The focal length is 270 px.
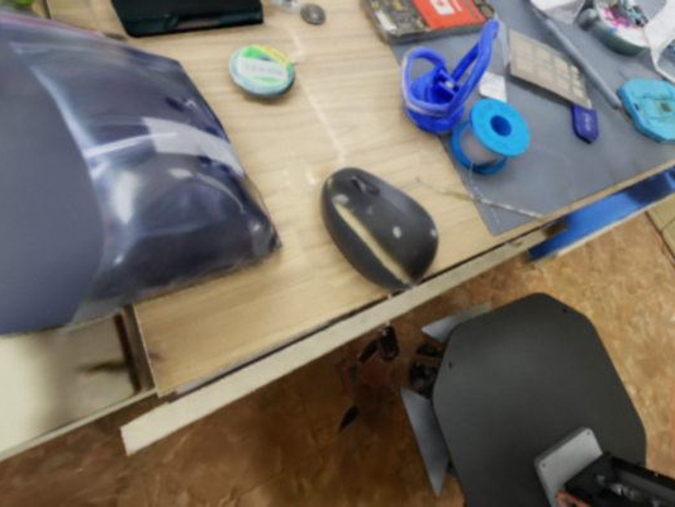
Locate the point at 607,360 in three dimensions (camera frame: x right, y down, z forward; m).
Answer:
(0.712, 0.281, 0.646)

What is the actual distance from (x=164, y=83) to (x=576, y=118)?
0.381 meters

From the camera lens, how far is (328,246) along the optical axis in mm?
193

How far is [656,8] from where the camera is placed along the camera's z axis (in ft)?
1.282

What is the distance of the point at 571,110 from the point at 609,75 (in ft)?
0.379

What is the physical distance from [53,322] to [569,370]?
900 millimetres

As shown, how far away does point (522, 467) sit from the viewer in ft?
1.783

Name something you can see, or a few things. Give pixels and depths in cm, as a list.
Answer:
- white tissue (659, 37): 31.7 cm
- black computer mouse (397, 254): 16.4 cm
- blue solder wire spool (503, 140): 20.8 cm
- blue suction cup (435, 89): 21.5 cm

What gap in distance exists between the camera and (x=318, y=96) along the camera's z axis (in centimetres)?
22.9

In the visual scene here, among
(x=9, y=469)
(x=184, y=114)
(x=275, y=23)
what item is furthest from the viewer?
(x=9, y=469)

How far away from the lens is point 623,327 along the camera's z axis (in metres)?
1.062

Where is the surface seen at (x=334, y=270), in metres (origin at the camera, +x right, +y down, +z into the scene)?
(0.000, 0.012, 0.189)

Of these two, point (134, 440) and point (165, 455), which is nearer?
point (134, 440)

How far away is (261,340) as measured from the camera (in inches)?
6.70

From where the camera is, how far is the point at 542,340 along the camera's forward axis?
24.95 inches

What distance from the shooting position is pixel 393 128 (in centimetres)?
23.3

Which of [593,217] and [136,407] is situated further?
[136,407]

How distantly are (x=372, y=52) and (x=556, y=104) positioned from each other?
212 mm
